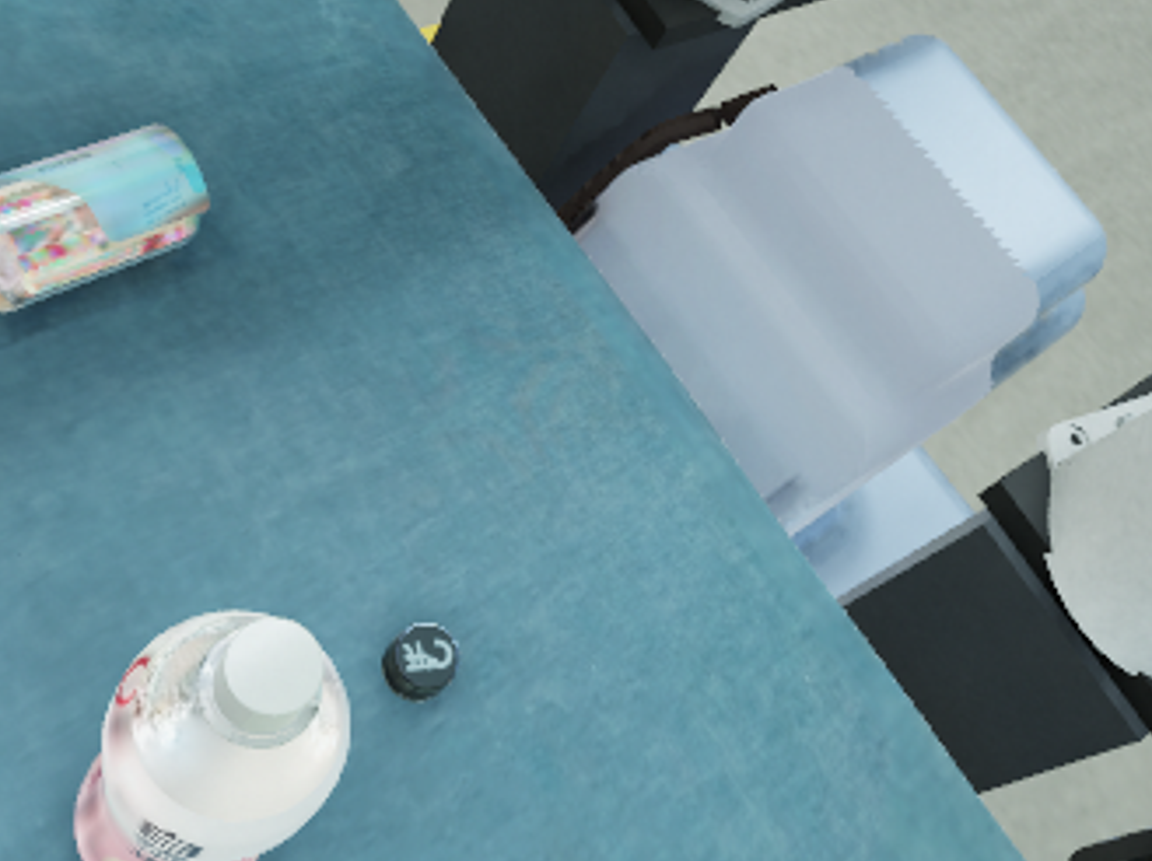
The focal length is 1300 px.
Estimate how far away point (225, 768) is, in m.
0.337
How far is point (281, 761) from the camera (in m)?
0.342
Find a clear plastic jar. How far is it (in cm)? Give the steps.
Position in the image: (103, 194)
Edge pixels: (61, 154), (106, 272)
Size in the image = √((106 − 61)² + (272 − 154)²) = 126 px
Actual size ≈ 5.2 cm
Depth = focal length × actual size ÷ size in the image = 1300 × 5.2 ÷ 126 = 53.7 cm
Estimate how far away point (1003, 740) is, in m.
0.780
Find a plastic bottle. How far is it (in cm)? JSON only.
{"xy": [225, 715], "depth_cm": 32.9}
